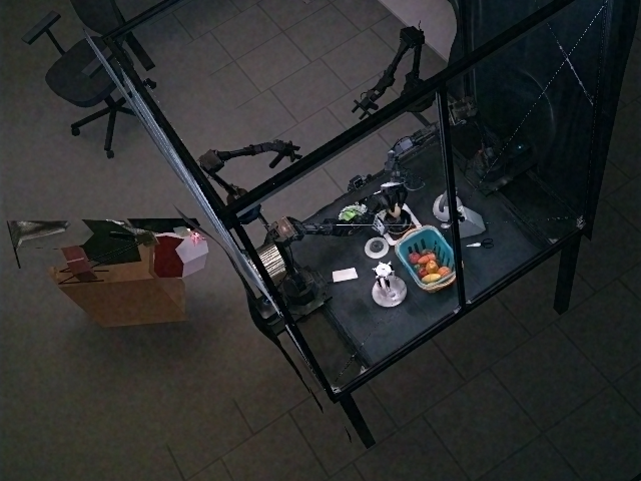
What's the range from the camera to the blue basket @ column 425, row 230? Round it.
Approximately 2.9 metres
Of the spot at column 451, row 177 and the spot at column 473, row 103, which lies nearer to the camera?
The spot at column 451, row 177
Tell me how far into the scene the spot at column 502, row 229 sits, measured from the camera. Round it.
Approximately 2.9 metres
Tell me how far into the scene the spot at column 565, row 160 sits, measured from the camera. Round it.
Approximately 2.7 metres
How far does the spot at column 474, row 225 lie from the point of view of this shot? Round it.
Approximately 2.9 metres
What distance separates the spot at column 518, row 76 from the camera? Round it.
Approximately 2.8 metres
